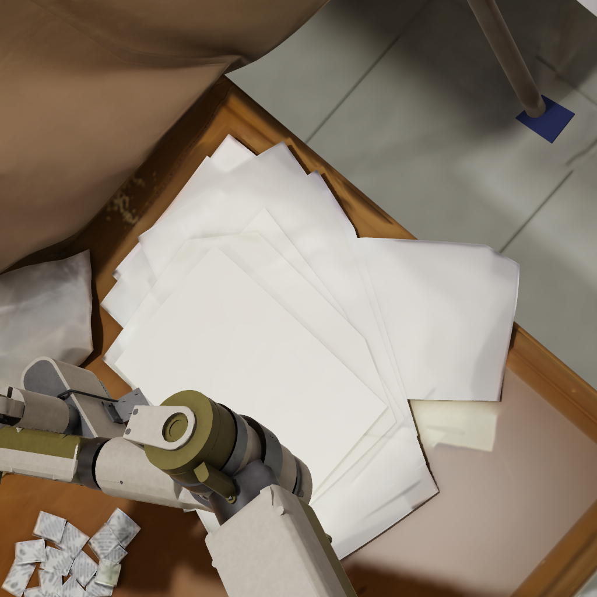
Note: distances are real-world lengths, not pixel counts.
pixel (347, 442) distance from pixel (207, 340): 21 cm
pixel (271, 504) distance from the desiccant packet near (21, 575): 74 cm
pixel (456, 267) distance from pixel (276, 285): 20 cm
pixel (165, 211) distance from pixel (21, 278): 19 cm
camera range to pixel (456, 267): 173 cm
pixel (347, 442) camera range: 171 cm
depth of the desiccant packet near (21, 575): 182 cm
